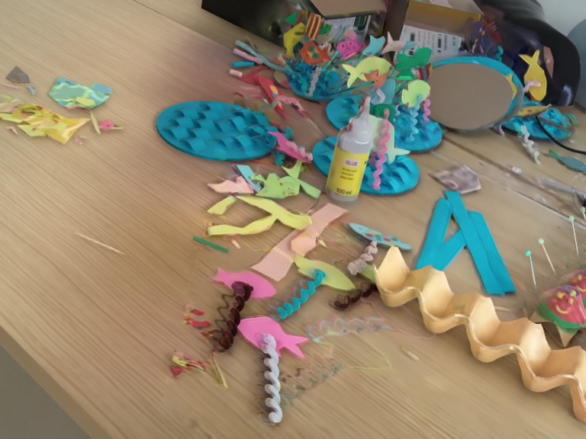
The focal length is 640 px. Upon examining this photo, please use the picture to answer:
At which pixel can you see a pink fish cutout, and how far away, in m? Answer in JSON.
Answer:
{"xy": [264, 337], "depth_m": 0.550}

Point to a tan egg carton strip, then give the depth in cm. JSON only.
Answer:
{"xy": [394, 282], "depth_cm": 63.7}

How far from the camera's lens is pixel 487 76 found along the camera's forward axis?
1027 millimetres

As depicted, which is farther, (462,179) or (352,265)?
(462,179)

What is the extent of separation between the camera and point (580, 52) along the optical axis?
47.50 inches

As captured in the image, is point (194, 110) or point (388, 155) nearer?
point (388, 155)

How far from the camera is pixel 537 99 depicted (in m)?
1.071

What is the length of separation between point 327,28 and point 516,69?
14.08 inches

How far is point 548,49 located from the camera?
1083mm

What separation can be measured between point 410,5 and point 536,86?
0.861ft

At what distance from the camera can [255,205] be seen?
2.359 feet

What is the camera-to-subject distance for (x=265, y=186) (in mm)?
756

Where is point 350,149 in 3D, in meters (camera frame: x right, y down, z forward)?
(0.065, -0.080, 0.731)

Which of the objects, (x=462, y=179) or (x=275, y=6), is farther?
(x=275, y=6)

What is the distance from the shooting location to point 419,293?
22.89 inches

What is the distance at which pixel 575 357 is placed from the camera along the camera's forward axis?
55.5 cm

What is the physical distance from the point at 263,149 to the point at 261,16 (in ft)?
1.436

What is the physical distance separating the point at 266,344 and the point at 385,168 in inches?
14.24

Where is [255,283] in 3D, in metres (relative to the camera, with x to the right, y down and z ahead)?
(-0.036, 0.061, 0.618)
